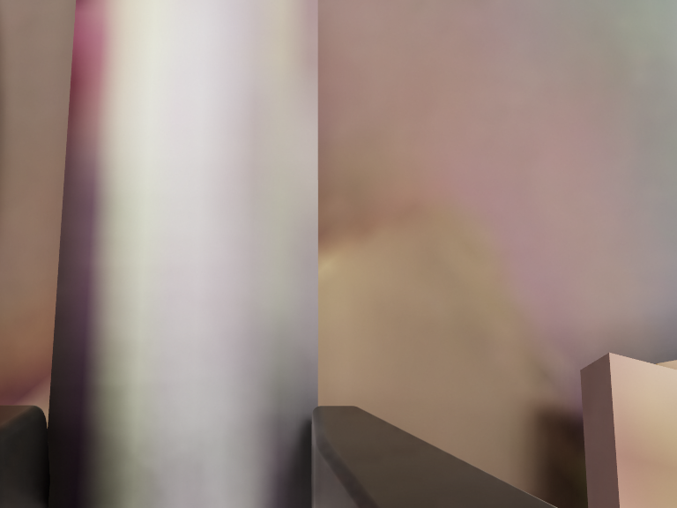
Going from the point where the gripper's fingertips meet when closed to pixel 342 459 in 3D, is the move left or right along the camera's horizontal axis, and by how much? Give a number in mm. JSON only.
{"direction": "right", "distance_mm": 17}

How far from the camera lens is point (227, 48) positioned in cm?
9.8

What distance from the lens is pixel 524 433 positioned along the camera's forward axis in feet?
0.47

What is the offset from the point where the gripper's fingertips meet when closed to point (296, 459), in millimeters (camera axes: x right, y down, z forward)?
(13, -1, 1)

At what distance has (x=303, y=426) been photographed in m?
0.09

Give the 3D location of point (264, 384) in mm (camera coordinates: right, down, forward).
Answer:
(-7, 12, 87)

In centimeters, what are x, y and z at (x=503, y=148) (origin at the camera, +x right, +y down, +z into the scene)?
(2.8, -1.8, 15.7)

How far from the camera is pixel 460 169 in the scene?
0.15 metres

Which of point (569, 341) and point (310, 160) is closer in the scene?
point (310, 160)

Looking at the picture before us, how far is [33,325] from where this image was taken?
14.2cm

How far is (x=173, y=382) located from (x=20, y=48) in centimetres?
9.4

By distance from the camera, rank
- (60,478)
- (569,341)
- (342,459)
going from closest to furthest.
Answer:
(342,459)
(60,478)
(569,341)

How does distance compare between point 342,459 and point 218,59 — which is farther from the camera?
point 218,59

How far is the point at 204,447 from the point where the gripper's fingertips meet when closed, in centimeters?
0.5

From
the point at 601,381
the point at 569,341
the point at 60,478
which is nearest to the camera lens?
the point at 60,478

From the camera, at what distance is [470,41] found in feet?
0.53

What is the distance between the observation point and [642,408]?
113mm

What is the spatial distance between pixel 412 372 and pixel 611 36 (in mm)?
71

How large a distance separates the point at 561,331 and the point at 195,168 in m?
0.08

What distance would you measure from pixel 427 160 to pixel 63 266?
80mm

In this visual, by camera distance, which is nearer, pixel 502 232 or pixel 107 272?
pixel 107 272

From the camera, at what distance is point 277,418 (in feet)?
0.28

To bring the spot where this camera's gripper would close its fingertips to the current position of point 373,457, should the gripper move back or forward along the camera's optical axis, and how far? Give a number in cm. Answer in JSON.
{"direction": "back", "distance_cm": 2.2}

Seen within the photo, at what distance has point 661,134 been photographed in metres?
0.16

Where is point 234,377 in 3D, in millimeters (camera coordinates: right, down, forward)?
(-10, 12, 87)

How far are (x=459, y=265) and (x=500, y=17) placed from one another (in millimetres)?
47

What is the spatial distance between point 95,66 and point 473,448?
0.08m
